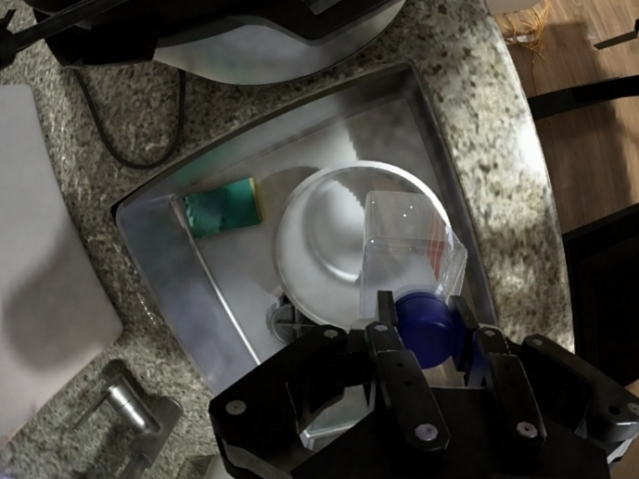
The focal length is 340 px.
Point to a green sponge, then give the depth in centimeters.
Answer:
(228,214), 49.0 centimeters

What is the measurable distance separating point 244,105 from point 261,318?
1.145 feet

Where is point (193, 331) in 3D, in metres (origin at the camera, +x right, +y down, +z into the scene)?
(-0.180, 0.123, 0.449)

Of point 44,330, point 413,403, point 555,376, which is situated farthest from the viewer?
point 44,330

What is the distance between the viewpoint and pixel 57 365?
11.45 inches

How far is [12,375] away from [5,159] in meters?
0.244

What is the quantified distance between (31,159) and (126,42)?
35.7cm

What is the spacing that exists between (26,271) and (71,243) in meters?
0.077

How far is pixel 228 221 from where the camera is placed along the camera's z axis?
0.493m

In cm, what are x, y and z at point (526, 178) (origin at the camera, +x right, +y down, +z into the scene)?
(20.1, -6.6, 29.3)

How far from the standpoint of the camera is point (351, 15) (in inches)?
4.54

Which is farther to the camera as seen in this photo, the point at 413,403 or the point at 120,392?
the point at 120,392

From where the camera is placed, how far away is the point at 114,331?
38.2cm

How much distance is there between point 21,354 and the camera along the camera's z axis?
25.6 cm

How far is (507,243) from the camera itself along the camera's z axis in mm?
312

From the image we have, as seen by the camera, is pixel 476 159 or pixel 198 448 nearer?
pixel 476 159

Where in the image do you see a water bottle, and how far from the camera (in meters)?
(407,229), 0.199 meters

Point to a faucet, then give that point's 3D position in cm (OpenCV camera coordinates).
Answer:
(158,431), at (-22.1, 24.0, 36.8)

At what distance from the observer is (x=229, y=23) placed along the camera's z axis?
127mm

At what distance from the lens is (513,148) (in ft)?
0.947
